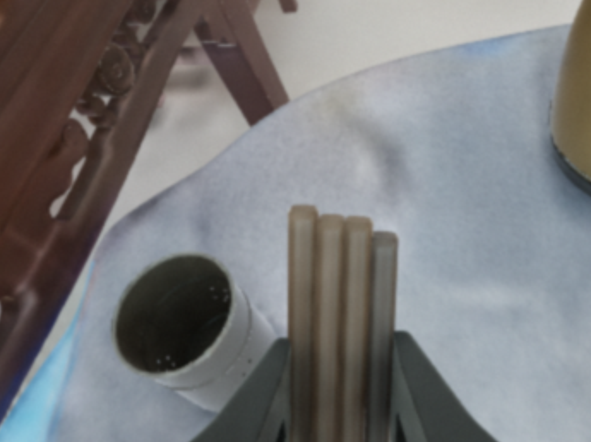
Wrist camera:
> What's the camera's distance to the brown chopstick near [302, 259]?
Roughly 11 centimeters from the viewpoint.
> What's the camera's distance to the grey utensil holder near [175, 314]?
Roughly 44 centimeters from the viewpoint.
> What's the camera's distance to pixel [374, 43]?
Roughly 144 centimeters from the viewpoint.
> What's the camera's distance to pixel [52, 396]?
Roughly 49 centimeters from the viewpoint.
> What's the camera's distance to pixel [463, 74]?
Roughly 53 centimeters from the viewpoint.
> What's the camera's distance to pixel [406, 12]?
Roughly 147 centimeters from the viewpoint.
